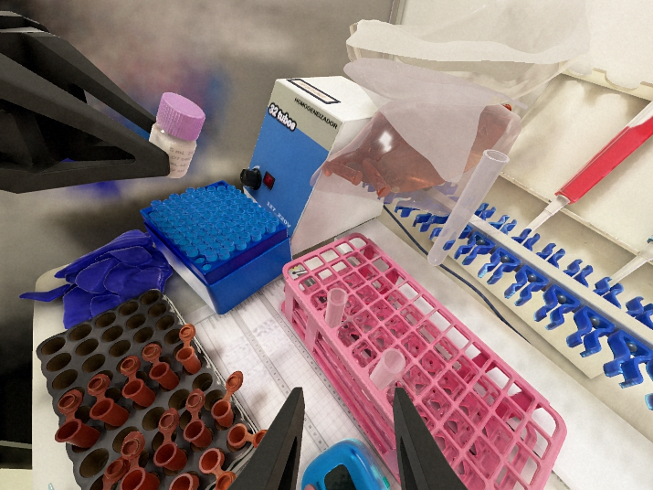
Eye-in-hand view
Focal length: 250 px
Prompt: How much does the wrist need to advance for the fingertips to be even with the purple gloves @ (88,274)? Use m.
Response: approx. 0.145 m

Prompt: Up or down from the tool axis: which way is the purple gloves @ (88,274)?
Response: down

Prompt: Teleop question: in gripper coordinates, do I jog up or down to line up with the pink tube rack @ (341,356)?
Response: down

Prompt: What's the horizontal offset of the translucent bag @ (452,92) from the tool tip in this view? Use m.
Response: right by 0.079 m

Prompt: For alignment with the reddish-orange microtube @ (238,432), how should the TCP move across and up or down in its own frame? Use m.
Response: left by 0.084 m, then down by 0.111 m

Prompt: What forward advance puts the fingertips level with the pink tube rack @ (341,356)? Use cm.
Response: approx. 7.6 cm

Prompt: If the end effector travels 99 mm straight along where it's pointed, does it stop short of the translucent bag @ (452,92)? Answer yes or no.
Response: yes

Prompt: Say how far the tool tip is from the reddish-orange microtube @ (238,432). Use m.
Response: approx. 0.146 m

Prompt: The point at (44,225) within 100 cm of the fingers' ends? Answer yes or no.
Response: yes

